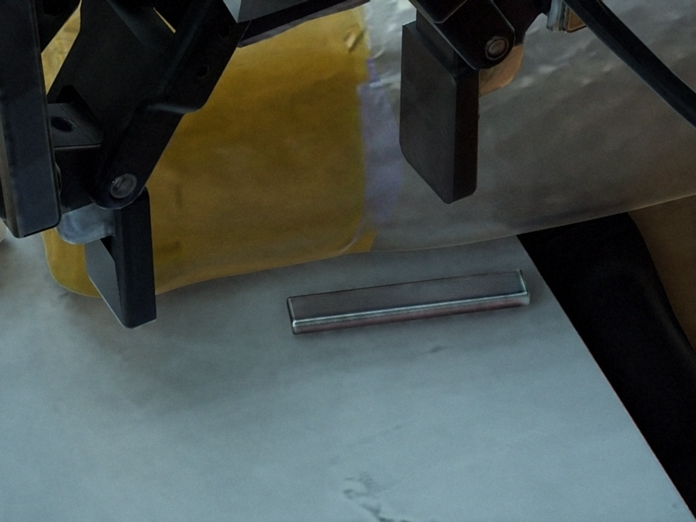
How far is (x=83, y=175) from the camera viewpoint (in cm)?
54.9

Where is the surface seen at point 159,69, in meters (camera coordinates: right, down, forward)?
(-0.036, -0.036, 0.533)

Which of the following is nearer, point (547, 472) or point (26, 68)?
point (26, 68)

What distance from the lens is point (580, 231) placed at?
718 millimetres

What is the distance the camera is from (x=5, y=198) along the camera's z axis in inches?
20.94

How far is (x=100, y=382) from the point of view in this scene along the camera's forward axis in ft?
2.19

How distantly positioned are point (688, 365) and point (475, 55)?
13.4cm

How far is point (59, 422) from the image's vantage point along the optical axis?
0.66m

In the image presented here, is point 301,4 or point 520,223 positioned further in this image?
point 520,223

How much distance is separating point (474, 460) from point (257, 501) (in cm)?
5.1

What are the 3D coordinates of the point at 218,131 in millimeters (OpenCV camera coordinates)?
(-30, -30, 657)

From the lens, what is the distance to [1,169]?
0.53 meters

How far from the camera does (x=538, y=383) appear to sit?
0.67 metres

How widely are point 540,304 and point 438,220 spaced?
0.03 m

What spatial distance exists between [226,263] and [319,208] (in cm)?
2.8

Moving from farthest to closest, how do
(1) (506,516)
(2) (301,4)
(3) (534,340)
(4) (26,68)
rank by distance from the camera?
(3) (534,340) → (1) (506,516) → (2) (301,4) → (4) (26,68)

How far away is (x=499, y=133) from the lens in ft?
2.21

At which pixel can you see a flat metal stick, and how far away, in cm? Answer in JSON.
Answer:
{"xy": [496, 292], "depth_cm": 68.6}
